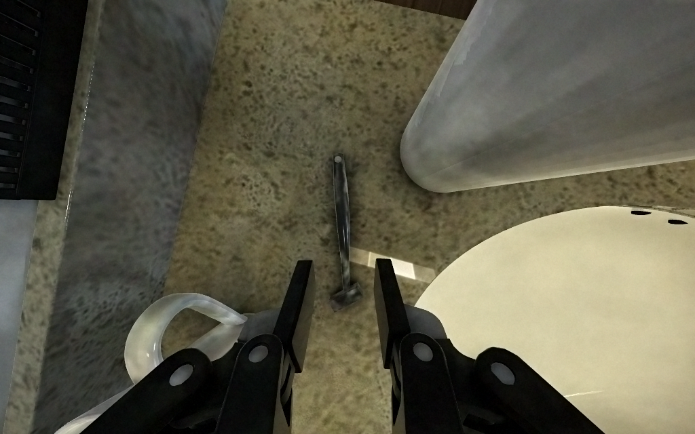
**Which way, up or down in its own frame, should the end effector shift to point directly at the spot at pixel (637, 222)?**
Down

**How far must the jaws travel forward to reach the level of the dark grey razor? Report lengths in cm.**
4.9 cm

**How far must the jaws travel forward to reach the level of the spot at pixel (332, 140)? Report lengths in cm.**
11.4 cm

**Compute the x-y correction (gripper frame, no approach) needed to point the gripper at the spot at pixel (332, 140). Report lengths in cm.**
Left by 1.1 cm / up by 4.9 cm

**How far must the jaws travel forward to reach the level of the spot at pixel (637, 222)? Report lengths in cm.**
11.9 cm

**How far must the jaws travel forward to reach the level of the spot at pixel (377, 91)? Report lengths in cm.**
12.7 cm

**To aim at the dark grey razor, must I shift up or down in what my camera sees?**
Down

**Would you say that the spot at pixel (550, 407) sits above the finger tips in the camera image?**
No

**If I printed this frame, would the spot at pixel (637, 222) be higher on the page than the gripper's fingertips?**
Yes

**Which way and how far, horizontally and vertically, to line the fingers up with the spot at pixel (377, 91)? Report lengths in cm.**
Right by 2.7 cm / up by 8.6 cm

